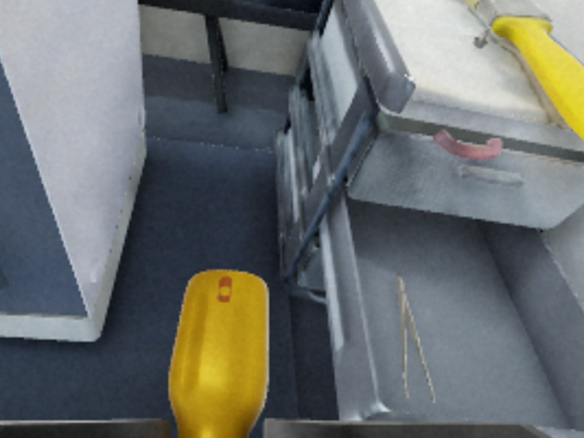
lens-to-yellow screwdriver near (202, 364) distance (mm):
98
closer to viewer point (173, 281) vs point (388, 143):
point (388, 143)
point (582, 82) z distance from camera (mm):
185
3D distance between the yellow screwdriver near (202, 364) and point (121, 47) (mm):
182
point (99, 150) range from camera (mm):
177
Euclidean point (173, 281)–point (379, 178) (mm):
150
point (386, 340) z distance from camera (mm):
208
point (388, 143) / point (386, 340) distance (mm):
99
